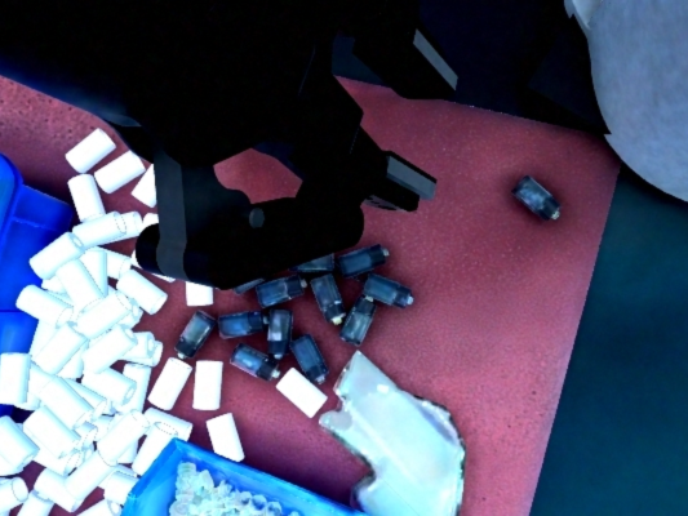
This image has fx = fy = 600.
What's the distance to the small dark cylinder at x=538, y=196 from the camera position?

Roughly 0.306 meters

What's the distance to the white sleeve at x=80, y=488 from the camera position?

Roughly 0.298 meters

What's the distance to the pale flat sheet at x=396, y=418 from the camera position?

Roughly 0.308 meters

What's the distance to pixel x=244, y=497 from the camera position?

Roughly 0.296 meters

